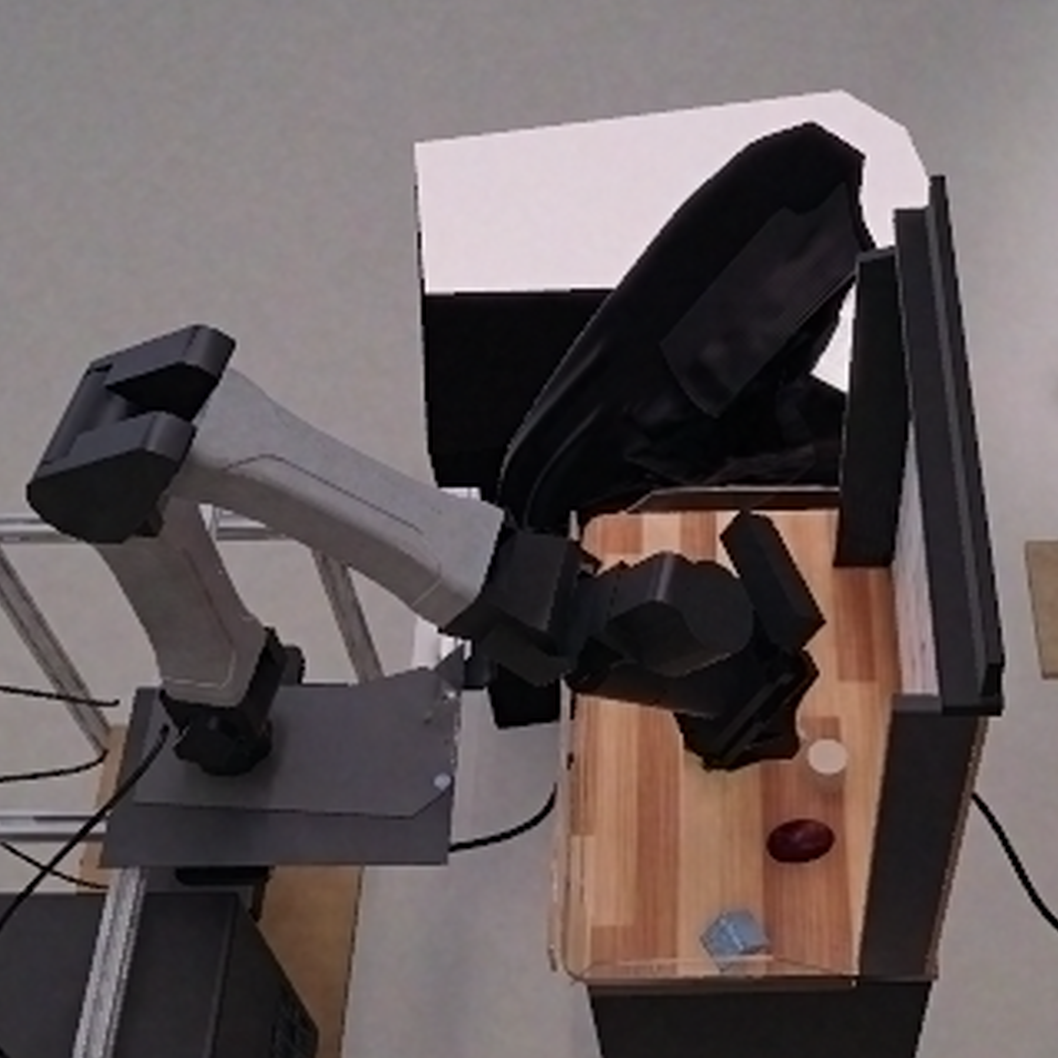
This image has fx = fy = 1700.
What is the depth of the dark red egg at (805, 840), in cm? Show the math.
Physical span: about 4.9 cm
Endpoints: (766, 840), (835, 840)
Span in pixels = 835 - 766 = 69 px
Depth = focal length * physical span / span in pixels = 1700 * 4.9 / 69 = 120.7 cm
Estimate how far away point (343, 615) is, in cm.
153.1
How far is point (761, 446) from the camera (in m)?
1.507
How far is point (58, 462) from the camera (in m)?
0.925
